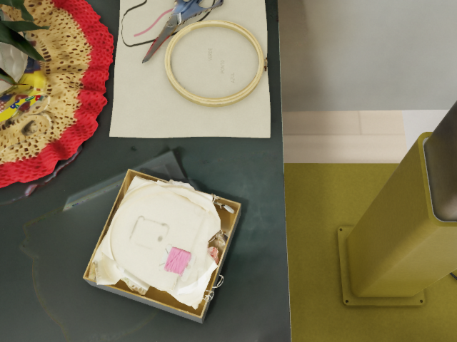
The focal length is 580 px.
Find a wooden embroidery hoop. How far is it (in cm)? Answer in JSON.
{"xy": [221, 103], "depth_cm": 87.5}
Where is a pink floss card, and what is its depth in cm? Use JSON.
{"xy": [173, 260], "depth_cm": 73.3}
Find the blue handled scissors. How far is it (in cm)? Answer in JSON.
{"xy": [192, 11], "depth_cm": 94.0}
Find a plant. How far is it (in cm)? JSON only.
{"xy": [11, 38], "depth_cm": 78.3}
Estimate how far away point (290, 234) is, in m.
1.314
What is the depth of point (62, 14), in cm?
94.4
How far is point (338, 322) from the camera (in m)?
1.240
